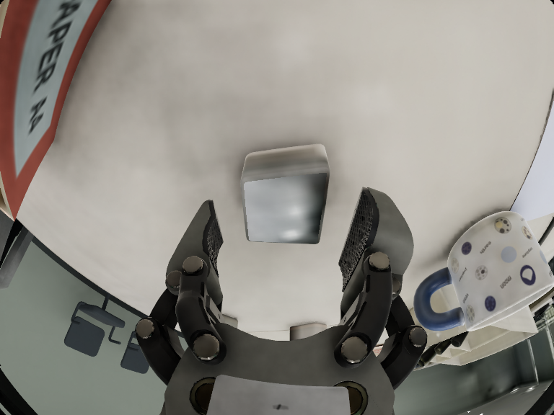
(1) Check which of point (348,401) and point (524,188) is farther from the camera.
Solution: point (524,188)
(2) Measure how far the white mug seen at (512,272) and the small rounded block seen at (270,198) are from each other.
Solution: 18.7 cm
(3) Which object has the greater depth, the small rounded block seen at (270,198) or point (455,287)?
Solution: point (455,287)
(4) Where along the depth axis is the white mug seen at (512,272), counting from the camera?
Solution: 10.9 cm
(5) Measure point (288,216) to point (524,188), straight line.
Solution: 21.3 cm
(6) Looking at this photo, would you say point (406,347) is nearer to the camera than point (288,216)? True or false?
Solution: true
